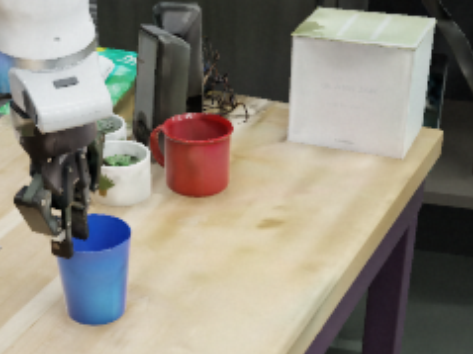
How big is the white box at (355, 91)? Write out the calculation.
True size ≈ 18.5 cm
Edges: (348, 150), (365, 12)
Apparent size = √((365 - 348)² + (150 - 12)²) = 139 px
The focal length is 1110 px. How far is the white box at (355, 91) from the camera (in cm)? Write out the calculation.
Distance = focal length · true size / apparent size = 1110 · 18.5 / 139 = 147.7 cm
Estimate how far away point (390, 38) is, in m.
1.412
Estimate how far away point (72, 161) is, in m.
1.039
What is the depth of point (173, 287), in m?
1.218
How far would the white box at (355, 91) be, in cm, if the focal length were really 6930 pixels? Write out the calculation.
Distance = focal length · true size / apparent size = 6930 · 18.5 / 139 = 922.3 cm
